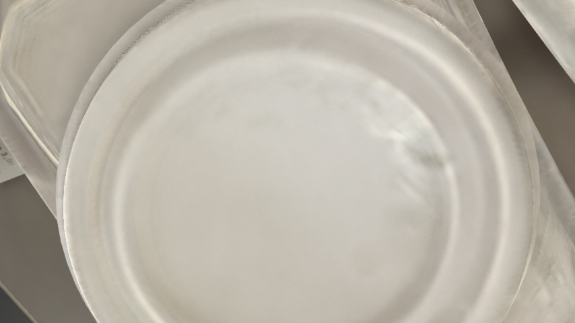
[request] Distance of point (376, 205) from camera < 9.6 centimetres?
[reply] no
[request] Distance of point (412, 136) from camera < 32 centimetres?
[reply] yes
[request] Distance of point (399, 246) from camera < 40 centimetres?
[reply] yes
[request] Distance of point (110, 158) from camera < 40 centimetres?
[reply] yes
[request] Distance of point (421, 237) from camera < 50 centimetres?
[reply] yes
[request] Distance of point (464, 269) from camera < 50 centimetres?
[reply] yes
